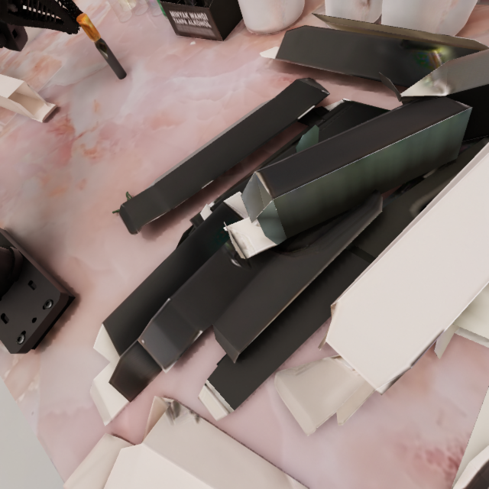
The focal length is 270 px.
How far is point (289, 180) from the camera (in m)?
0.196
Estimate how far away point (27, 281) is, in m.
0.284
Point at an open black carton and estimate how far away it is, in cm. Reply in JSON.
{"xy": [299, 195], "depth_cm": 19.3}
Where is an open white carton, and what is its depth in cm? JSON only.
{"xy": [416, 277], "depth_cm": 14.5}
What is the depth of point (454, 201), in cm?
15.2
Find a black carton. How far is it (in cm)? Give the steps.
Pixel: (219, 150)
Edges: (123, 223), (319, 83)
Apparent size = sqrt((319 - 123)^2 + (223 - 83)^2) = 241 px
True size: about 25.2 cm
Distance from the camera = focal length * true size / apparent size = 270 * 25.2 / 241 = 28.2 cm
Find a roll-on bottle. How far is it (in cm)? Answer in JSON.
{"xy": [108, 55], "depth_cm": 40.8}
